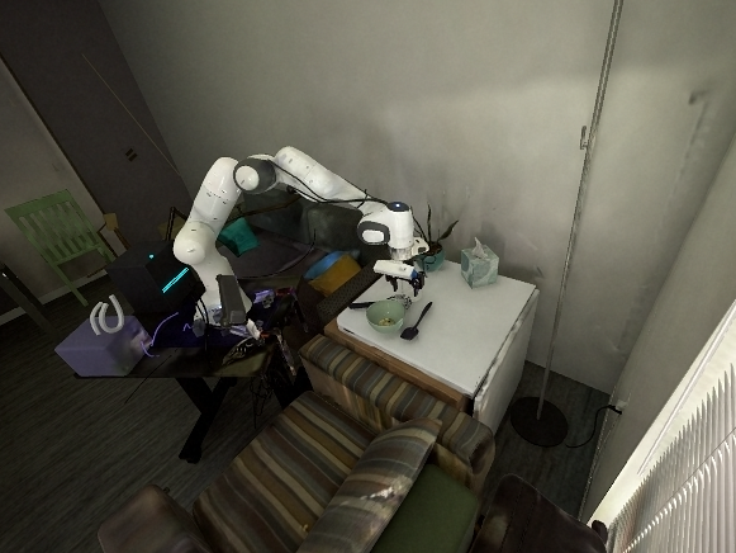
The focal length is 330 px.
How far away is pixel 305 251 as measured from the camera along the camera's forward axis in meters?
2.314

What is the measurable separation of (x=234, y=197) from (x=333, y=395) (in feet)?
2.749

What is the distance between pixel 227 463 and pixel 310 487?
79.2 cm

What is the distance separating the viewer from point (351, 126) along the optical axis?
1.784 metres

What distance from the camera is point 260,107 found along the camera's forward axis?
2.196 metres

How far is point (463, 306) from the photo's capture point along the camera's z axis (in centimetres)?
132.4

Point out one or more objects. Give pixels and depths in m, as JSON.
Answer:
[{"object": "small computer", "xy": [150, 270], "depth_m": 1.344}, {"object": "teal cushion", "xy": [240, 240], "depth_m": 2.398}, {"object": "green bowl", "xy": [388, 308], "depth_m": 1.321}, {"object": "tissue box", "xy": [476, 277], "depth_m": 1.368}, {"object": "floor lamp", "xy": [554, 429], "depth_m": 1.536}]

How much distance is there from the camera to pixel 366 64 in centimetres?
153.1

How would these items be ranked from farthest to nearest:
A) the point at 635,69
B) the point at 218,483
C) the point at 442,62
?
1. the point at 442,62
2. the point at 218,483
3. the point at 635,69

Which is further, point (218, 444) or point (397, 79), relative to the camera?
point (218, 444)

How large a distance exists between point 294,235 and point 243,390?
1057 mm

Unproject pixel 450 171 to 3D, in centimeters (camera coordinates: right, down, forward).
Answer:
(38.8, -49.4, 155.5)

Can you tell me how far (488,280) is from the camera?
1393 mm

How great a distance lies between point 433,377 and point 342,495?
0.435 meters

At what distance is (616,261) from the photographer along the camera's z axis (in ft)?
4.279

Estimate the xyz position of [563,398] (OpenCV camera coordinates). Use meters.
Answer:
(0.980, 0.613, 1.673)

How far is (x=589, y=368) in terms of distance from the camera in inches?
64.91

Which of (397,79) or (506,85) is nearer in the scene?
(506,85)
